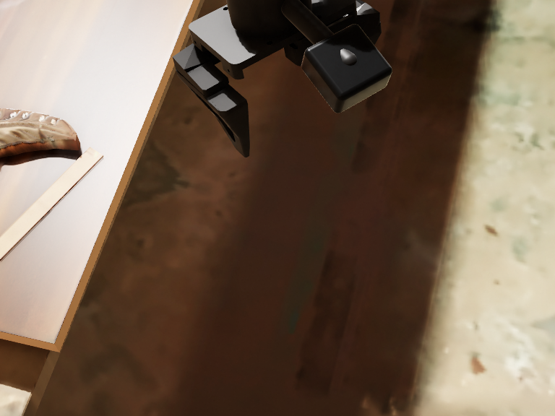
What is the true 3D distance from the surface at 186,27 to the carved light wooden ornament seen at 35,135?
About 0.212 meters apart.
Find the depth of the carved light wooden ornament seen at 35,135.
Roughly 0.984 meters from the viewpoint.
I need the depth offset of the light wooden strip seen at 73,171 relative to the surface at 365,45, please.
The light wooden strip seen at 73,171 is 0.359 meters farther back.
